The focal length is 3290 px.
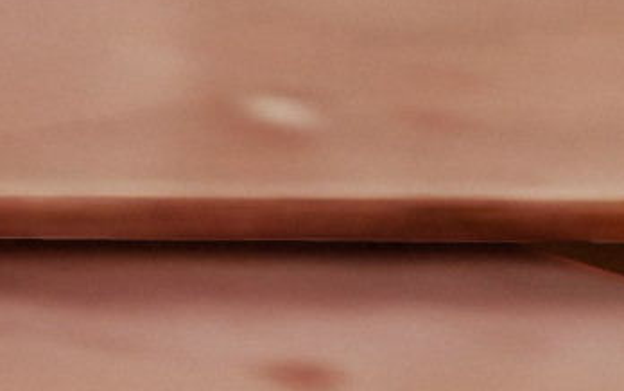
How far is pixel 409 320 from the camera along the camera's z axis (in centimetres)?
39.7

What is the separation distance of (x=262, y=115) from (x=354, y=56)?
2.0cm

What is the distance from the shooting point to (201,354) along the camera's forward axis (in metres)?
0.390

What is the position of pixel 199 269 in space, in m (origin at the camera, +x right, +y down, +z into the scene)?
(-0.014, 0.009, 0.406)

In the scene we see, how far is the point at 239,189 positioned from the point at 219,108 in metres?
0.020

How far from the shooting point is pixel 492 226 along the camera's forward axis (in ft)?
1.340

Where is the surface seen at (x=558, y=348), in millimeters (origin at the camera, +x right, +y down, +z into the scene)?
(29, 18, 392)

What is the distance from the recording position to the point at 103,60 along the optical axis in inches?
17.11

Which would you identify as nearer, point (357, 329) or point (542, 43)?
point (357, 329)

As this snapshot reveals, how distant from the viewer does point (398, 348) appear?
1.285 ft

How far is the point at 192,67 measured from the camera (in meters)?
0.433

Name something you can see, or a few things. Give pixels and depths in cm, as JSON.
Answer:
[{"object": "small flat wooden board", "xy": [33, 128], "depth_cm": 41.9}]

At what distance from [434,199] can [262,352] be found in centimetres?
3.2

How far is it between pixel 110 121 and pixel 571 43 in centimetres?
6.4

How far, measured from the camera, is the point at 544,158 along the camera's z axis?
1.360 feet

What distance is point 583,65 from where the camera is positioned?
435 mm

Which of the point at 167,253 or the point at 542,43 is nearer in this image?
the point at 167,253

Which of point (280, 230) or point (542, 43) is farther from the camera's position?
point (542, 43)
